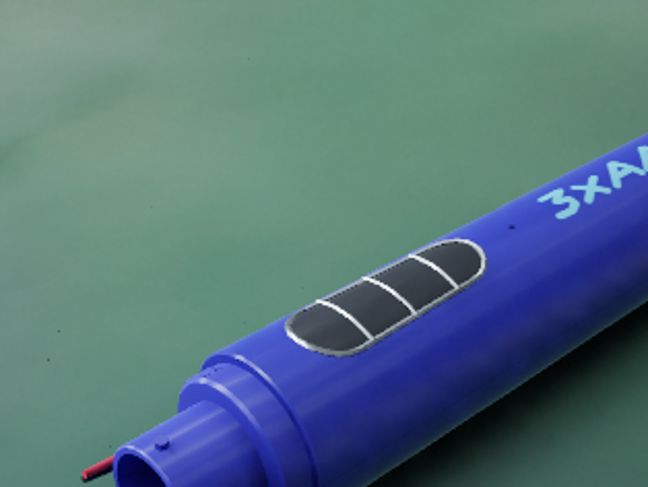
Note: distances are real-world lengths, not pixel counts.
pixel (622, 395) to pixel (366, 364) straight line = 2.6 inches
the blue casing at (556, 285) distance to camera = 21.7 inches
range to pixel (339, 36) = 29.5 inches
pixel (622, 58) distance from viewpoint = 27.6 inches
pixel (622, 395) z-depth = 22.0 inches
